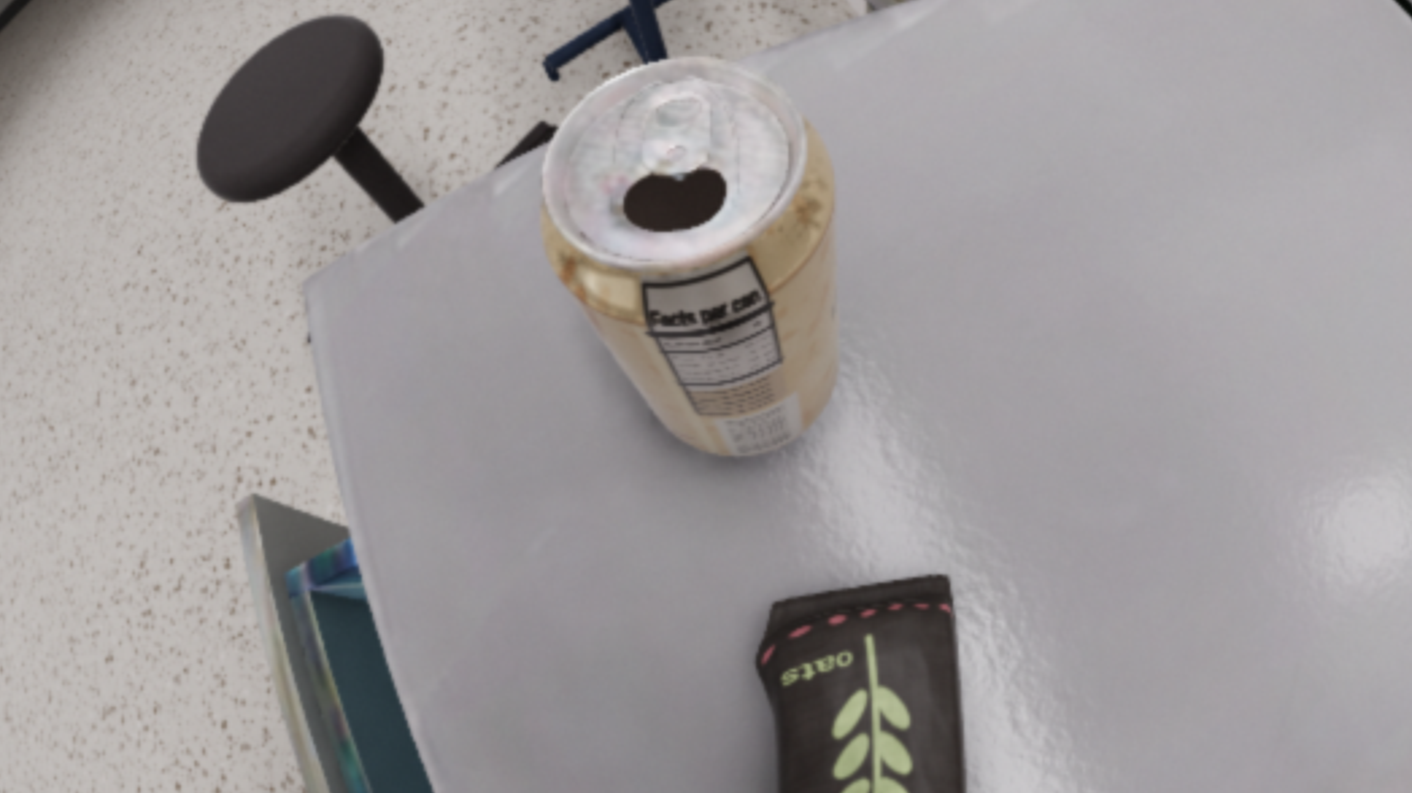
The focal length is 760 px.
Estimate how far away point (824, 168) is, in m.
0.150
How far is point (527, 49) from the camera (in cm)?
140.6
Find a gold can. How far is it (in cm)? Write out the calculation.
Position in the image: (722, 346)
Edge pixels: (548, 260), (836, 253)
Size in pixels = sqrt((836 - 548)^2 + (260 - 253)^2) = 288 px
True size ≈ 6.2 cm
Depth = focal length * true size / size in pixels = 760 * 6.2 / 288 = 16.4 cm
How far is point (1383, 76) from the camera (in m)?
0.279
